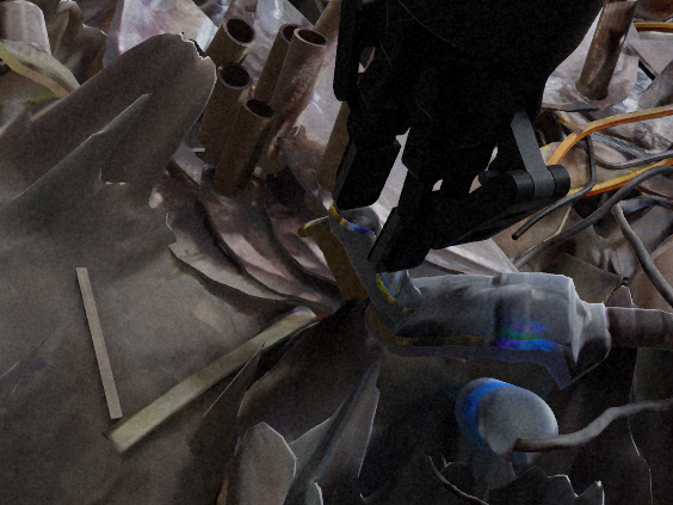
In this image, which is closer: the thin wooden lath seen at <93, 314> or the surface at <372, 105>?
Answer: surface at <372, 105>
Calculate the distance from the thin wooden lath seen at <93, 314> to the pale olive-yellow strip seen at <167, 402>. Measure in centimeters. Number only.
Answer: 7.5
I'm trying to tell which is farther from the camera, the pale olive-yellow strip seen at <167, 402> or the surface at <425, 102>.
Answer: pale olive-yellow strip seen at <167, 402>
how much further is the surface at <454, 268> than the surface at <351, 213> from the cam
Measure in centimeters. Number only.
Answer: 11.5
What's the z-distance of the surface at <424, 295> from the camera (centimeters)? Number only.
Answer: 56.6
In this picture, how far from the camera is the surface at <143, 429> (centimeters)? Number only.
Answer: 52.6
Now find how far the surface at <351, 213> is from the surface at <143, 429>. Measure in centimeters. Number only.
Answer: 17.5
